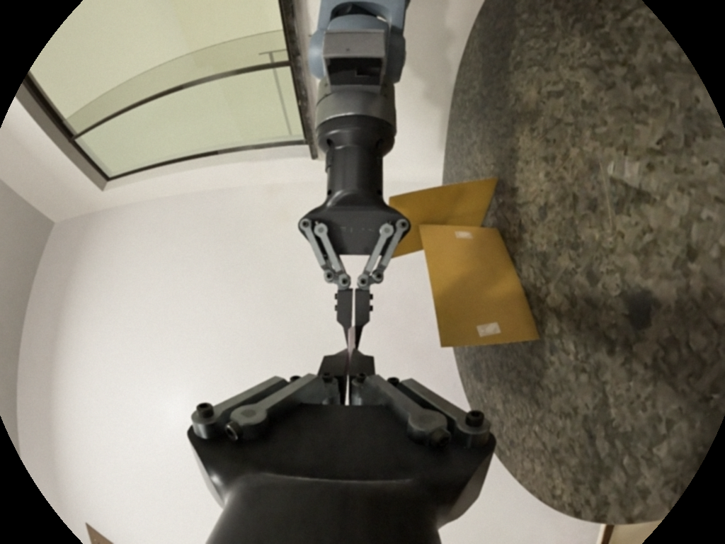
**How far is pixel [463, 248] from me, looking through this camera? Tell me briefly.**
Approximately 35.2 centimetres.

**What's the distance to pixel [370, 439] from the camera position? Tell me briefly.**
About 6.6 centimetres from the camera.

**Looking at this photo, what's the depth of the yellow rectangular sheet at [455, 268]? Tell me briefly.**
I'd say 32.9 centimetres.

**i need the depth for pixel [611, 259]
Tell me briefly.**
That's 15.8 centimetres.

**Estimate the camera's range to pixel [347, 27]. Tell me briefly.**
It's about 17.1 centimetres away.

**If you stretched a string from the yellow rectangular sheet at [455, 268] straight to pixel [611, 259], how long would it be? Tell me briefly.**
~19.4 centimetres

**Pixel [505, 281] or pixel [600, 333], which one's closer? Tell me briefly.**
Pixel [600, 333] is nearer the lens.

